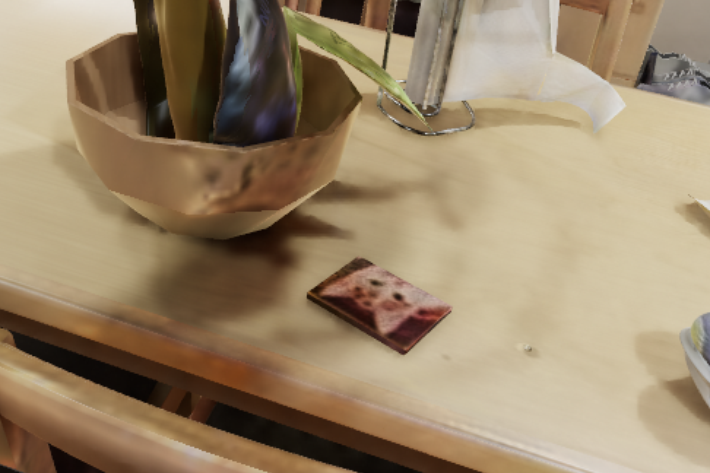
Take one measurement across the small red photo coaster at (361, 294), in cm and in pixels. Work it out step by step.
Actual size ≈ 9.7 cm
Edge pixels: (332, 274), (429, 332)
Size in the image = √((429 − 332)² + (332 − 274)²) = 113 px
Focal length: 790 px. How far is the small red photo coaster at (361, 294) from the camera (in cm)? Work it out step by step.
Distance = focal length × actual size ÷ size in the image = 790 × 9.7 ÷ 113 = 67.8 cm
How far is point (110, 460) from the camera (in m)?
0.409
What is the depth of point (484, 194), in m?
0.820
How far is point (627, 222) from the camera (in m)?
0.806
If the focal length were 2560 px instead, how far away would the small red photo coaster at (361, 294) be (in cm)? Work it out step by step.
Distance = focal length × actual size ÷ size in the image = 2560 × 9.7 ÷ 113 = 219.8 cm
